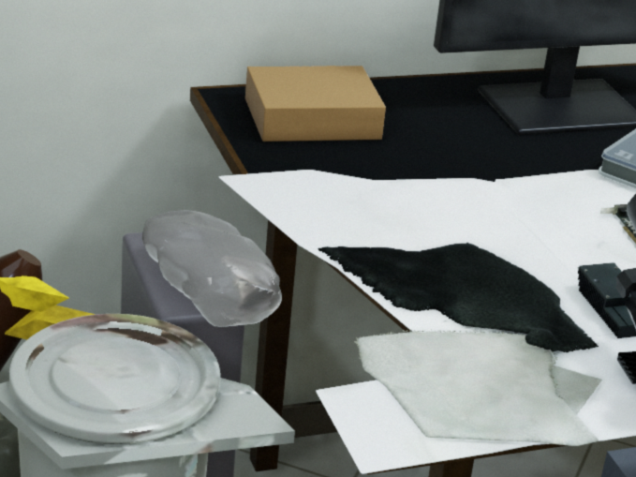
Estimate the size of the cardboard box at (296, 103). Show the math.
Real size ≈ 22.8 cm
Endpoints: (247, 104), (382, 102)
Apparent size = √((382 - 247)² + (104 - 102)²) = 135 px
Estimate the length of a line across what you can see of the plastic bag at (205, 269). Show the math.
Real size ≈ 12.1 cm
Endpoints: (182, 293), (240, 235)
Apparent size = √((240 - 182)² + (293 - 235)²) = 82 px
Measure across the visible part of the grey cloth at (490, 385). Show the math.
Real size ≈ 28.4 cm
Endpoints: (375, 379), (593, 392)
Apparent size = √((593 - 375)² + (392 - 379)²) = 218 px
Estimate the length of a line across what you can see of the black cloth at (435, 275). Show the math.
Real size ≈ 34.3 cm
Endpoints: (335, 247), (564, 312)
Apparent size = √((564 - 335)² + (312 - 247)²) = 238 px
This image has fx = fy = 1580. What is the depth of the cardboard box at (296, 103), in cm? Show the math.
Depth = focal length · real size / apparent size = 1580 · 22.8 / 135 = 266.8 cm
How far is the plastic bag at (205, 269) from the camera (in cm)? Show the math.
Depth = focal length · real size / apparent size = 1580 · 12.1 / 82 = 233.1 cm
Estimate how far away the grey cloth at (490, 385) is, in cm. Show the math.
Depth = focal length · real size / apparent size = 1580 · 28.4 / 218 = 205.8 cm
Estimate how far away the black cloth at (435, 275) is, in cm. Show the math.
Depth = focal length · real size / apparent size = 1580 · 34.3 / 238 = 227.7 cm
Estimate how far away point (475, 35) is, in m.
2.607
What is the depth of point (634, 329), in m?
2.160
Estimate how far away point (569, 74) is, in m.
2.754
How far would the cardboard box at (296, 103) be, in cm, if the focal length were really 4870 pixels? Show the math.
Depth = focal length · real size / apparent size = 4870 · 22.8 / 135 = 822.5 cm
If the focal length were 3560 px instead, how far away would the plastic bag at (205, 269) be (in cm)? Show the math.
Depth = focal length · real size / apparent size = 3560 · 12.1 / 82 = 525.3 cm
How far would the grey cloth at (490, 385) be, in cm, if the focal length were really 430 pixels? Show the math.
Depth = focal length · real size / apparent size = 430 · 28.4 / 218 = 56.0 cm
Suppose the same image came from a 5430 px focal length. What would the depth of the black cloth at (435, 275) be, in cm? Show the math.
Depth = focal length · real size / apparent size = 5430 · 34.3 / 238 = 782.6 cm
